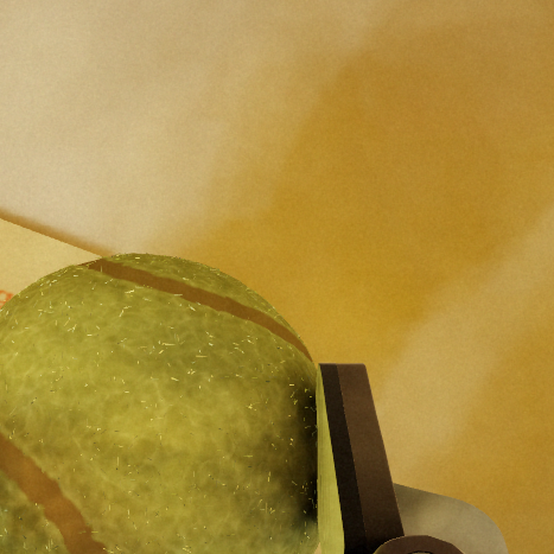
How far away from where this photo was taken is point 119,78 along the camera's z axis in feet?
0.90

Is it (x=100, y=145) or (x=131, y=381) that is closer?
(x=131, y=381)

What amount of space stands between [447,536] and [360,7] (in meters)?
0.20

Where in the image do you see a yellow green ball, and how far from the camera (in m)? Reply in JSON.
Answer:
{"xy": [70, 471], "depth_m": 0.128}

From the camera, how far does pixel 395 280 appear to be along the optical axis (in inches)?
10.03

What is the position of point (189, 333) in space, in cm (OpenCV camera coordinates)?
(-1.2, 0.8, 13.7)

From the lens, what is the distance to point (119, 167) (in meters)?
0.26

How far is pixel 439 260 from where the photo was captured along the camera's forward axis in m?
0.26

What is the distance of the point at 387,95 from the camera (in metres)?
0.28

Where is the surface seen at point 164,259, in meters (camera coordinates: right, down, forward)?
(-0.018, -0.003, 0.153)

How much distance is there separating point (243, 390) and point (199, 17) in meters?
0.17

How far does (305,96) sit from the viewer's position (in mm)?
274

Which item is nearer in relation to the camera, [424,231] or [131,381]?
[131,381]

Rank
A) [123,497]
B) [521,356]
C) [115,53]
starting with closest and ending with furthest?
[123,497] → [521,356] → [115,53]

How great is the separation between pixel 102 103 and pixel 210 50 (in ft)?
0.11

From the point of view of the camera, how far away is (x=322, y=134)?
0.27m

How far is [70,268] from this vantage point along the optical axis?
152 mm

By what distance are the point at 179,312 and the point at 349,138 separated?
0.14m
